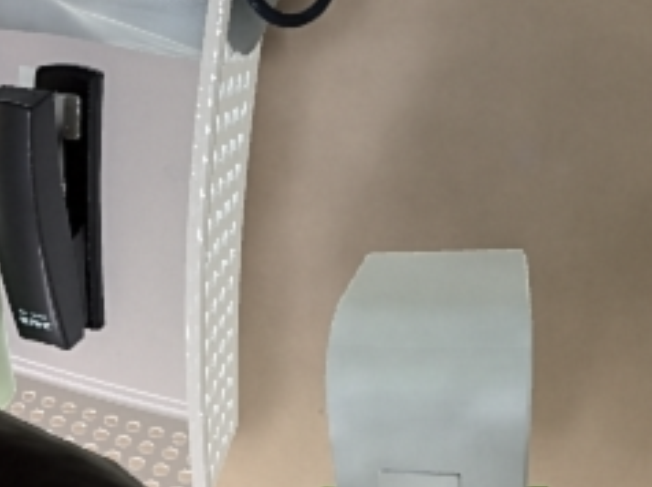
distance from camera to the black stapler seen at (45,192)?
269 millimetres
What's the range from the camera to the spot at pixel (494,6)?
256 millimetres
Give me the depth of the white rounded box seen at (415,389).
158 millimetres
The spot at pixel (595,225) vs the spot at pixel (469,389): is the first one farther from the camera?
yes
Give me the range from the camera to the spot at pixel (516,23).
256 millimetres
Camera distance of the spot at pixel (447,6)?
260 millimetres
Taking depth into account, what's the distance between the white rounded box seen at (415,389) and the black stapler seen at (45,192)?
180 millimetres
